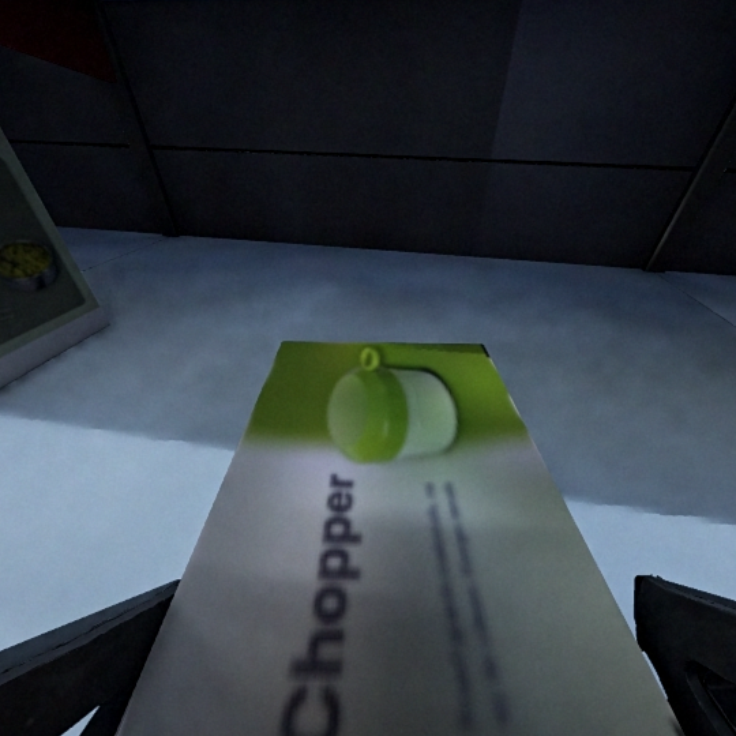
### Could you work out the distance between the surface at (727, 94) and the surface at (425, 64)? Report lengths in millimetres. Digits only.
385

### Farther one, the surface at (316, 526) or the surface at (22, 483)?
surface at (22, 483)

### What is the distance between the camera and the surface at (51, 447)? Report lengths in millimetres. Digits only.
224

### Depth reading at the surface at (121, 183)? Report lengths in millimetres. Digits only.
610

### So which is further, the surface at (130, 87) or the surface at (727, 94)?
surface at (130, 87)

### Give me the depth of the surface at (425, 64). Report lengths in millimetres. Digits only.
432

